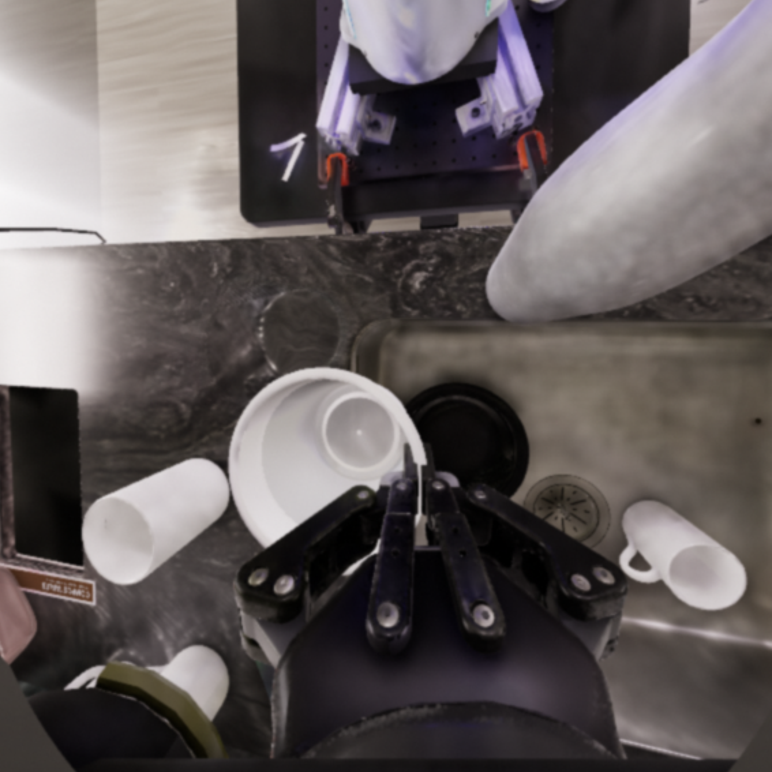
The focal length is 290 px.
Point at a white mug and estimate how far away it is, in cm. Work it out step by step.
Position in the image: (167, 523)
Opposite edges: (130, 485), (181, 548)
Apparent span = √((181 - 130)² + (548 - 485)²) = 81 px
Real span ≈ 7.4 cm
Depth = focal length × real span / apparent span = 290 × 7.4 / 81 = 26.5 cm
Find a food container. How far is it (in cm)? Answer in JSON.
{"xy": [3, 613], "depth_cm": 36.5}
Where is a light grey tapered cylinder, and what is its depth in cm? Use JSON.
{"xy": [720, 111], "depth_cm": 5.2}
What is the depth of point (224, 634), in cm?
33.8
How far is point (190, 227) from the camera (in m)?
1.32
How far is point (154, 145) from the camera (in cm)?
133.6
